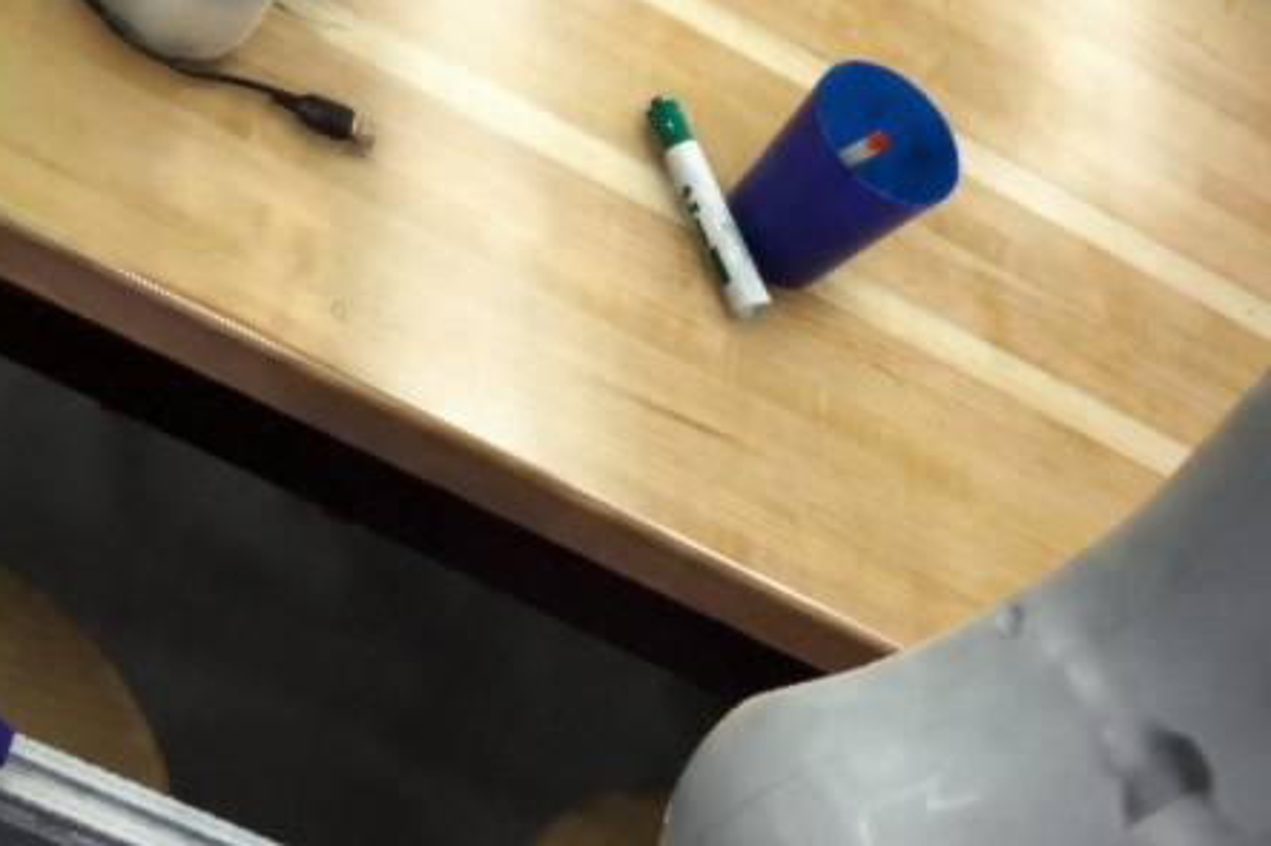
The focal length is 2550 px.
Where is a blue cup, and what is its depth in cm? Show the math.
Position in the image: (807, 239)
Opposite edges: (737, 230), (934, 103)
Apparent size = √((934 − 737)² + (230 − 103)²) = 234 px
Physical size ≈ 11.1 cm
Distance from the camera = focal length × physical size / apparent size = 2550 × 11.1 / 234 = 121.0 cm
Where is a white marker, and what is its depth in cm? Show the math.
Position in the image: (730, 256)
Opposite edges: (677, 143), (756, 315)
Apparent size = √((756 − 677)² + (315 − 143)²) = 189 px
Physical size ≈ 9.3 cm
Distance from the camera = focal length × physical size / apparent size = 2550 × 9.3 / 189 = 125.5 cm
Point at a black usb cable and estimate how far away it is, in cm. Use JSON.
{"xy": [345, 127], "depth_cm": 115.9}
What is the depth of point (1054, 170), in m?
1.400
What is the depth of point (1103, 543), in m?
0.673
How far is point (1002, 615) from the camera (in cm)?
68.2
